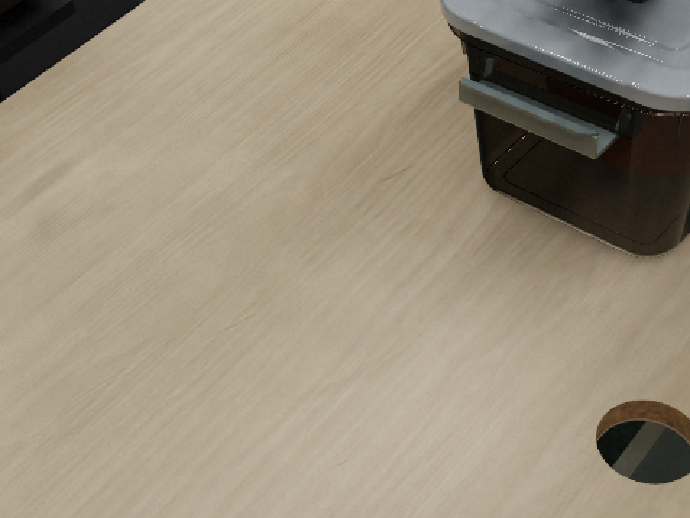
(1) need distance the point at (211, 507) to the translucent storage box at (564, 171)
(Unit: millimeters)
Solution: ~265 millimetres
(2) Which has the lower depth value, the point at (424, 227) or the point at (211, 507)?
Solution: the point at (211, 507)
(3) I want to know how far the translucent storage box at (564, 171) is from the camera. (Unit: millimeters)
Solution: ~624 millimetres
(4) Where along the depth axis is the point at (408, 385), counting from the camera, in millimeters?
Solution: ~593 millimetres
(5) Find the depth of the point at (203, 213). (Unit: millimeters)
Solution: ~701 millimetres
(6) How far is the point at (203, 213) to the point at (424, 227), in millimeters?
Solution: ~140 millimetres
(7) Tell me the distance from the viewpoint to the point at (391, 442). (Unit: millimeters)
Solution: ~569 millimetres
(8) Looking at this photo, what's the depth of the point at (420, 70), in millimeters?
Solution: ~783 millimetres
